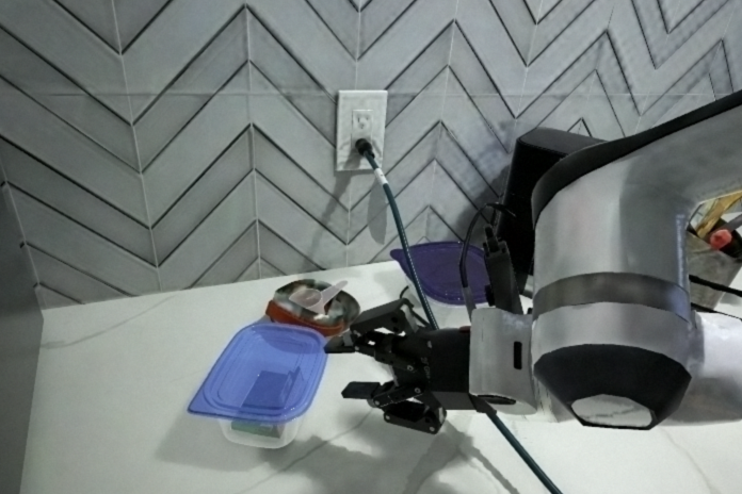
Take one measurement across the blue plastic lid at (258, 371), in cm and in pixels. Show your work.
Physical size ≈ 11.9 cm
Opposite edges: (213, 365), (320, 381)
Apparent size = √((320 - 213)² + (381 - 365)²) = 108 px
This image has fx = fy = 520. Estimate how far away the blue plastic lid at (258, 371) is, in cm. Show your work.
Depth = focal length × physical size / apparent size = 520 × 11.9 / 108 = 57.3 cm
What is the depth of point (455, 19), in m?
0.760
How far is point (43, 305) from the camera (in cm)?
72.8
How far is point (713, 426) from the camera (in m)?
0.665
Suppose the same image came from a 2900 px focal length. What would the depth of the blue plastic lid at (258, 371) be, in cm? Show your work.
Depth = focal length × physical size / apparent size = 2900 × 11.9 / 108 = 319.5 cm
